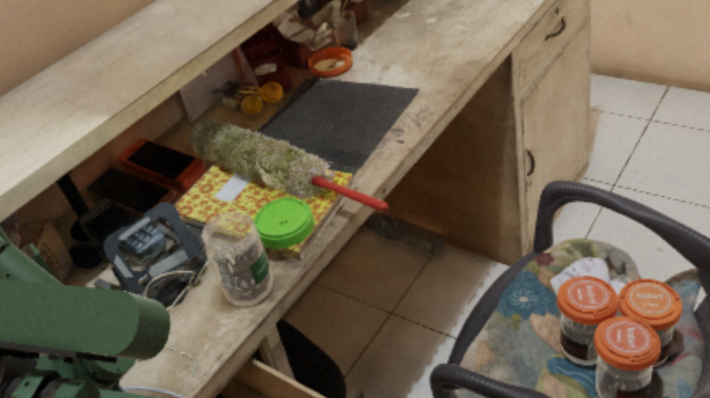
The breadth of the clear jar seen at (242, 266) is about 0.1 m.
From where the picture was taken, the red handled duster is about 1.4 m away.
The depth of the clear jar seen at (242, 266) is 1.2 m.
